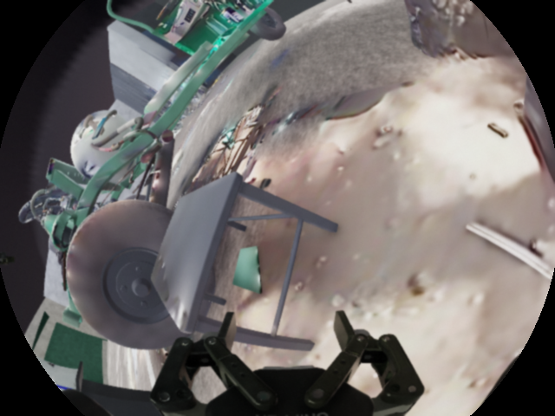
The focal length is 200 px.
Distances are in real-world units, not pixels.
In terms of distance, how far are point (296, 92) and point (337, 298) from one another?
74.1 centimetres

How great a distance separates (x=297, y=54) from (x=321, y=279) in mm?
1216

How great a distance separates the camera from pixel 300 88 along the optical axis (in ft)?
2.237

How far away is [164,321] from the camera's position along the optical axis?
15.79 inches

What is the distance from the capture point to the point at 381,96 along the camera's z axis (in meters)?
0.371

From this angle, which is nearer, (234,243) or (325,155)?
(325,155)

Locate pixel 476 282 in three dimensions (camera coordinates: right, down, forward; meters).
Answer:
(0.247, 0.092, 0.139)

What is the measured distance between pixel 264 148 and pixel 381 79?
44.2 cm

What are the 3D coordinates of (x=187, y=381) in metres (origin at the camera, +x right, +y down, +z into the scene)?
(-0.055, 0.107, 0.077)

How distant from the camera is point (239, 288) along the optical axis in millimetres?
437

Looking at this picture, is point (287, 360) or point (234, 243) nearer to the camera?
point (287, 360)

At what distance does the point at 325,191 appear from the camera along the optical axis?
0.384m

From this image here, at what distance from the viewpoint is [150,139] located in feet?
1.780

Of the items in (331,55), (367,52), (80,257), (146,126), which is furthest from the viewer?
(331,55)

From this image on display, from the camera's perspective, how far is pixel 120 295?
1.120ft

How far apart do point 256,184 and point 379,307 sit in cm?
46.8

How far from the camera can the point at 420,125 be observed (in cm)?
27.8
